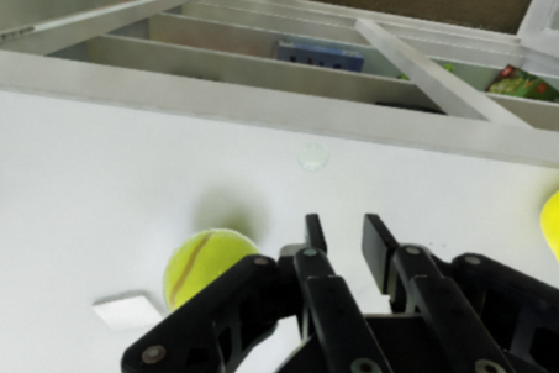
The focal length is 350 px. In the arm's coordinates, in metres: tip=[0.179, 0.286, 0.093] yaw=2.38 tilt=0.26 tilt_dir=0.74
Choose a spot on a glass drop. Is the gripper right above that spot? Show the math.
Glass drop: pixel (317, 153)
Going straight down, the gripper lands at: (329, 178)
Gap right in the picture ≈ -0.009 m
Gap up in the picture ≈ 0.022 m
Picture right, in the arm's axes = (cos(yaw), sin(yaw)) = (cos(2.38), sin(2.38)) = (-0.724, 0.690)
Picture up, in the arm's axes = (-sin(yaw), cos(yaw)) = (-0.690, -0.724)
Move = gap right · picture right + gap up · picture up = -0.009 · (-0.724, 0.690) + 0.022 · (-0.690, -0.724) = (-0.009, -0.022) m
Target = tip + move = (0.179, 0.286) + (-0.009, -0.022) = (0.170, 0.264) m
Distance to move = √((-0.009)² + (-0.022)²) = 0.024 m
Lined up (within 0.02 m)? 0.024 ≥ 0.02, so no
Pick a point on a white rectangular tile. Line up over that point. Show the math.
White rectangular tile: pixel (130, 311)
Going straight down, the gripper lands at: (329, 178)
Gap right in the picture ≈ -0.152 m
Gap up in the picture ≈ -0.123 m
Picture right, in the arm's axes = (cos(yaw), sin(yaw)) = (cos(2.38), sin(2.38)) = (-0.724, 0.690)
Picture up, in the arm's axes = (-sin(yaw), cos(yaw)) = (-0.690, -0.724)
Move = gap right · picture right + gap up · picture up = -0.152 · (-0.724, 0.690) + (-0.123) · (-0.690, -0.724) = (0.195, -0.016) m
Target = tip + move = (0.179, 0.286) + (0.195, -0.016) = (0.374, 0.270) m
Distance to move = √(0.195² + (-0.016)²) = 0.196 m
Lined up before the move (within 0.02 m)? 0.196 ≥ 0.02, so no
